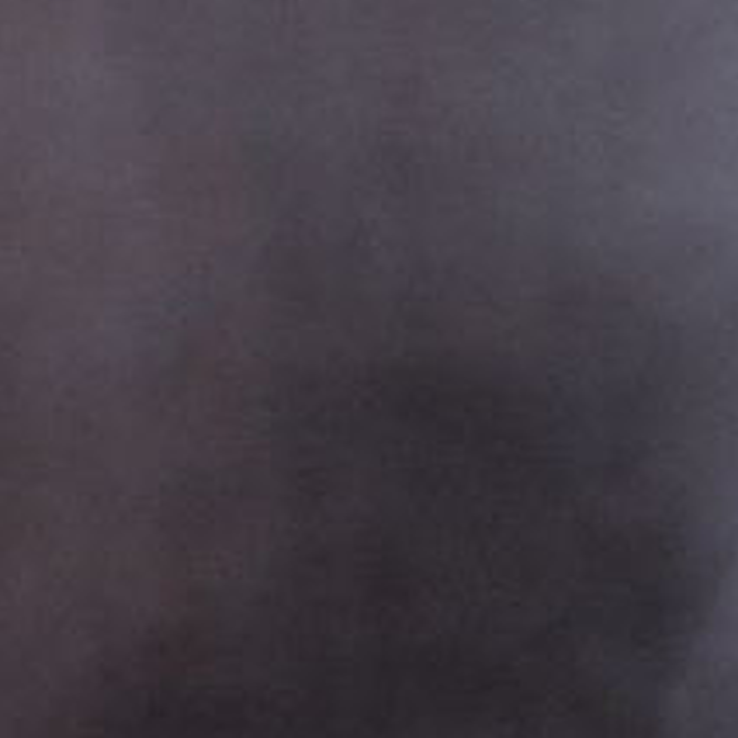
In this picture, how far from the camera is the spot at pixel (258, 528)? The spot at pixel (258, 528) sits about 14.1 cm away.
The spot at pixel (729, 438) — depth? 13.5 cm.
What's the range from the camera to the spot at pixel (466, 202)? 13.6 cm or so.
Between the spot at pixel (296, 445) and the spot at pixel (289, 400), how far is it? The distance is about 0.3 cm.
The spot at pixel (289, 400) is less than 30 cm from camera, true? Yes
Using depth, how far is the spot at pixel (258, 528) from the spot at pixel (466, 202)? roughly 2.7 cm
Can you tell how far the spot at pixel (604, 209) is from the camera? 13.5 cm or so.
